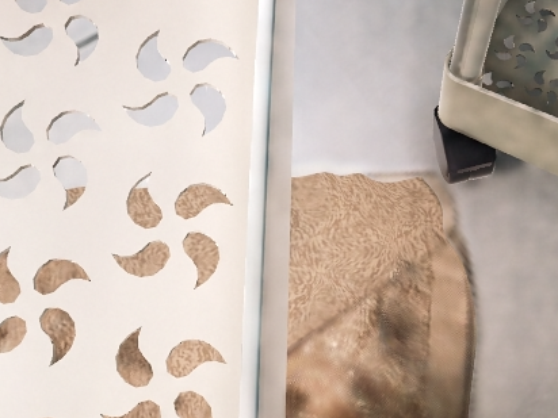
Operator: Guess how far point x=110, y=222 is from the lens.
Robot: 143 millimeters
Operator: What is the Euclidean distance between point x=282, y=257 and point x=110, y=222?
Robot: 36 millimeters
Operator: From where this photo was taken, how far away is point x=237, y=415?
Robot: 132 millimeters
